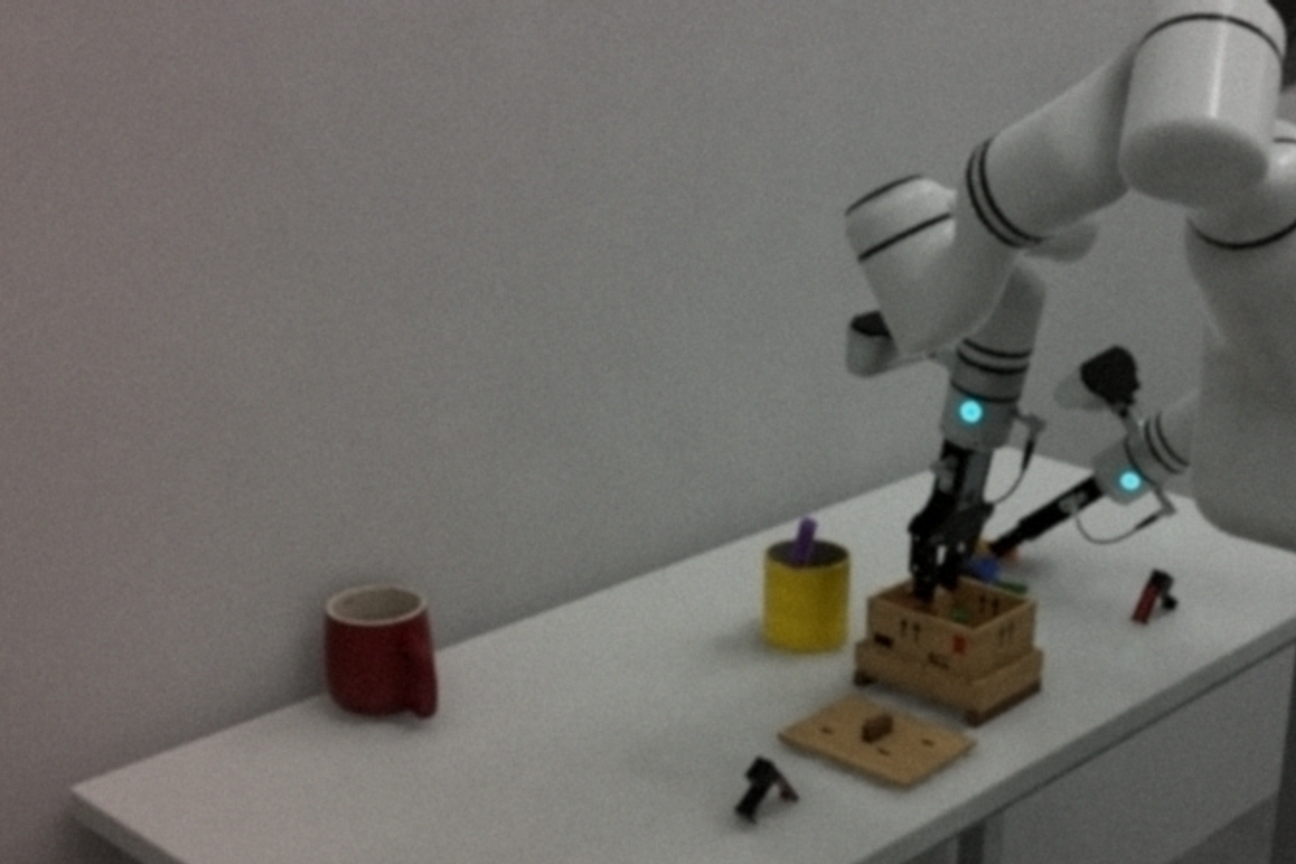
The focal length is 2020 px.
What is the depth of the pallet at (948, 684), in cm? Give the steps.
Physical span ~ 15.8 cm
Edges: (852, 680), (1041, 689)
Span in the image = sqrt((1041 - 852)**2 + (689 - 680)**2) = 189 px
Distance = focal length * physical span / span in the image = 2020 * 15.8 / 189 = 168.9 cm
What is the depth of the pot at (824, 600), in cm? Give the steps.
Physical span ~ 7.5 cm
Edges: (763, 594), (850, 597)
Span in the image = sqrt((850 - 763)**2 + (597 - 594)**2) = 87 px
Distance = focal length * physical span / span in the image = 2020 * 7.5 / 87 = 174.1 cm
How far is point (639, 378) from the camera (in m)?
1.861
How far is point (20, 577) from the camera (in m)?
1.449
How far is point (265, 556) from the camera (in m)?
1.602
